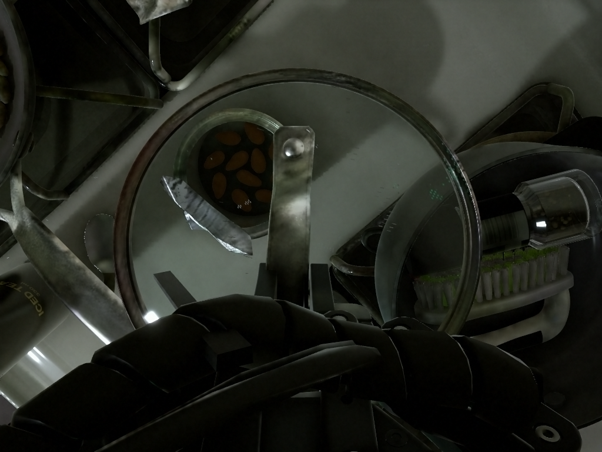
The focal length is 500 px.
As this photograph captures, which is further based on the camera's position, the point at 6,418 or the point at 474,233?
the point at 6,418

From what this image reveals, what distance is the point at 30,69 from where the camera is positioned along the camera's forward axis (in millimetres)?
300

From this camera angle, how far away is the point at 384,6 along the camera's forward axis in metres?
0.368

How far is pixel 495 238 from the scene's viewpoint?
307 millimetres

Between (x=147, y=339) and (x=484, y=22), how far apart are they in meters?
0.370

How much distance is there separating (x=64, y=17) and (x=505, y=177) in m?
0.343

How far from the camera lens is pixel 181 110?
0.698 ft

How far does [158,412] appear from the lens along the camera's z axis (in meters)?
0.149

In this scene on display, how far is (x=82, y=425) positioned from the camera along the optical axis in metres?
0.076

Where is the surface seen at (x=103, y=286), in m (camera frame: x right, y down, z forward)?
(-0.115, 0.035, 0.295)

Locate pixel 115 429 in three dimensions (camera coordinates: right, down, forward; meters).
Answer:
(-0.051, 0.056, 0.139)

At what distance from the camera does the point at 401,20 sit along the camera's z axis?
370 millimetres

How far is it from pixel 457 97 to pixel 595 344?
0.644ft

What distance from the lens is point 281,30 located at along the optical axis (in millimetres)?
370

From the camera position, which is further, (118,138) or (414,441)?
(118,138)

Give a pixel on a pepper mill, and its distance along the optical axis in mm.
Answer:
(554, 214), 299 mm

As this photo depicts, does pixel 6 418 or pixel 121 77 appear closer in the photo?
pixel 121 77

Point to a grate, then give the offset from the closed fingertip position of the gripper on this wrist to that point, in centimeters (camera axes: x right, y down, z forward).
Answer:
[46,195], offset (-18.0, -4.5, 16.2)

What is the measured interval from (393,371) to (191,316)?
0.130 ft
